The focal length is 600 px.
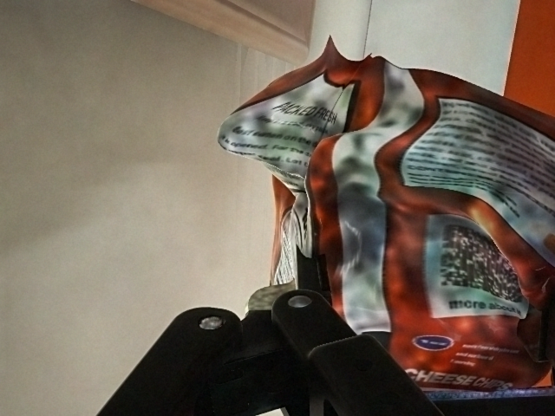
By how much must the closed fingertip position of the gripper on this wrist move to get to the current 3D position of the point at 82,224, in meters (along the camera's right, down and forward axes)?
(-0.095, -0.008, 0.012)

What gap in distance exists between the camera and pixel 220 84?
0.25 metres

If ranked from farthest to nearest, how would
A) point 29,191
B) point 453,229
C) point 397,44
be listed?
point 397,44, point 29,191, point 453,229

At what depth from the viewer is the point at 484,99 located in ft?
0.38

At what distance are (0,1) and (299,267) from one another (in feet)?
0.31

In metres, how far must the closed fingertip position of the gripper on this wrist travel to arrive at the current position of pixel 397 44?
0.30

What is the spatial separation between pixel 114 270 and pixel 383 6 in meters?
0.32

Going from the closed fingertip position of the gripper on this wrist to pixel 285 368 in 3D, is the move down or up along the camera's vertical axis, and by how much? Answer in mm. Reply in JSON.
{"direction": "down", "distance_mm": 20}

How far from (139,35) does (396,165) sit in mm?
108

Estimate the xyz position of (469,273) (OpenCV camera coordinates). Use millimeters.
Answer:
(47, 16, 146)

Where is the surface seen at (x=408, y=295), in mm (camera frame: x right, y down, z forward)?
(34, 23, 153)

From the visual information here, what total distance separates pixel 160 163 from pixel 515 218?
0.14 m

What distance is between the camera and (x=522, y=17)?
1.375 ft

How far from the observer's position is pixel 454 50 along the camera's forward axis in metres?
0.42

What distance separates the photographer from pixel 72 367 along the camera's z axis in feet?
0.63

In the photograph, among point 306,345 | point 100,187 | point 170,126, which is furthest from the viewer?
point 170,126

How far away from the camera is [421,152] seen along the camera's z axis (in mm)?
124

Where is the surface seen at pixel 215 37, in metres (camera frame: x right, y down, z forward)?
(-0.025, -0.068, 0.239)

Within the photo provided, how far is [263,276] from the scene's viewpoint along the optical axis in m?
0.33

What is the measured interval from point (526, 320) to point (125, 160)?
130 millimetres

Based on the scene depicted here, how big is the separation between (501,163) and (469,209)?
0.038 feet

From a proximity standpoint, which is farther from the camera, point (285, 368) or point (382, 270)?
point (382, 270)

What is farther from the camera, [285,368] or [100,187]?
[100,187]

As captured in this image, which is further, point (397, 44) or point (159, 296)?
point (397, 44)

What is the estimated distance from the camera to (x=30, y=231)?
164 mm

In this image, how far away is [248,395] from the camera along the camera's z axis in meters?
0.12

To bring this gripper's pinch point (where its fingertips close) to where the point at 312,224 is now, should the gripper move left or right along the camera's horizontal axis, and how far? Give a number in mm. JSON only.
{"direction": "left", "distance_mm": 27}
